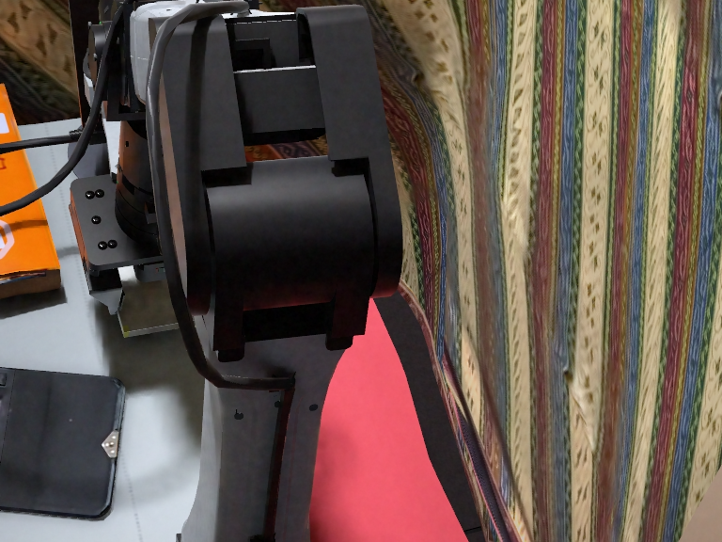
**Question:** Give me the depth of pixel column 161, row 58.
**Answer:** ~680 millimeters

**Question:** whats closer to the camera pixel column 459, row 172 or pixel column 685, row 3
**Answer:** pixel column 685, row 3

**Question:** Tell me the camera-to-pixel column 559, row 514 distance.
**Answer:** ~1266 millimeters

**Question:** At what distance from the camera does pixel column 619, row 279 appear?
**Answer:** ~1120 millimeters

